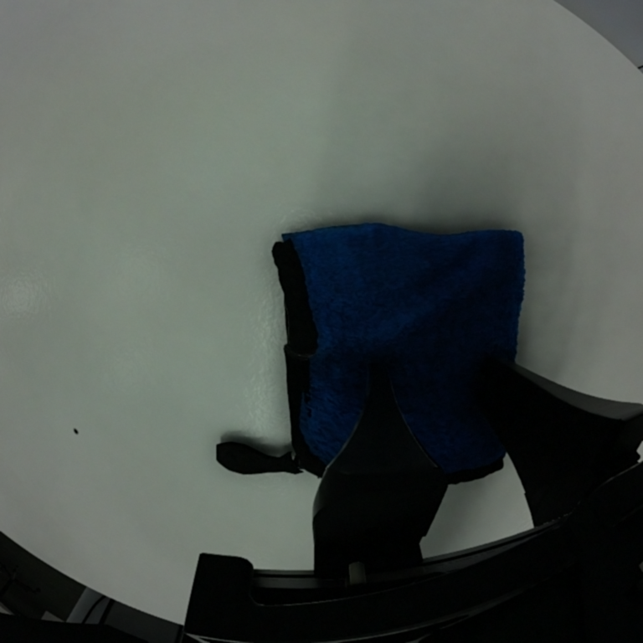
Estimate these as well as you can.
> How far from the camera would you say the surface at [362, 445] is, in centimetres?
About 6 centimetres.
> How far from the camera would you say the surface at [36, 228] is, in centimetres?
About 11 centimetres.
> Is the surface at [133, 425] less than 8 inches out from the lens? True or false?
True.
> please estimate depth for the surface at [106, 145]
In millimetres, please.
About 107 millimetres.
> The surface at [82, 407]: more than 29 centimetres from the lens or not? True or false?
False.
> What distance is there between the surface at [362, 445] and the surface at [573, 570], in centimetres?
About 5 centimetres.
